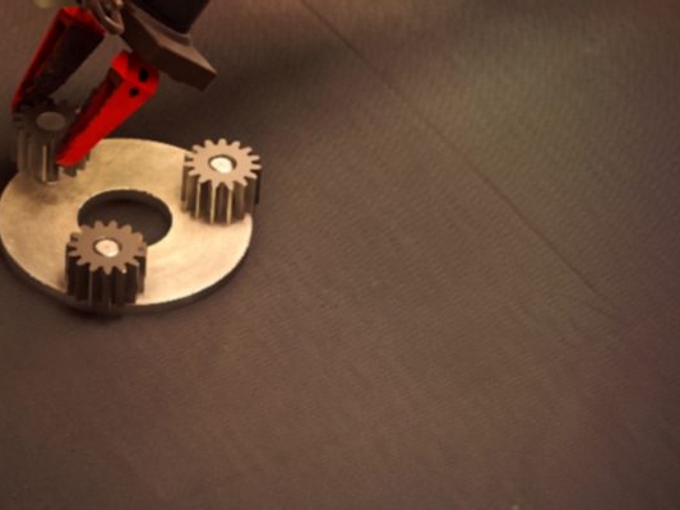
1. Tell me how far into the scene the metal gear located at [198, 189] sits, measured from the camera.
approximately 1.63 metres
2. Camera-to-spot at pixel [639, 72] range?
approximately 1.79 metres
3. Estimate how far from the lens the spot at pixel [82, 86] is.
approximately 1.74 metres
